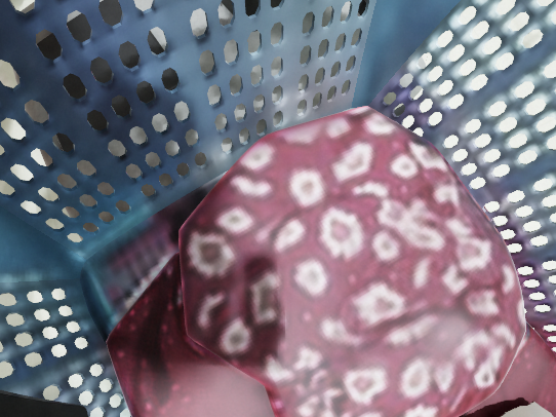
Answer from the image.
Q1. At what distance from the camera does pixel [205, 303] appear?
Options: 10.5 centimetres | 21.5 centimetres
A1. 21.5 centimetres

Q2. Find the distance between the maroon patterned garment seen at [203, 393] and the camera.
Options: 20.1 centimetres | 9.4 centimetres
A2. 20.1 centimetres

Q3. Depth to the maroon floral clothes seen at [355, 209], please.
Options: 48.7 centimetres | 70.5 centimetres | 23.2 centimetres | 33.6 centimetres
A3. 23.2 centimetres

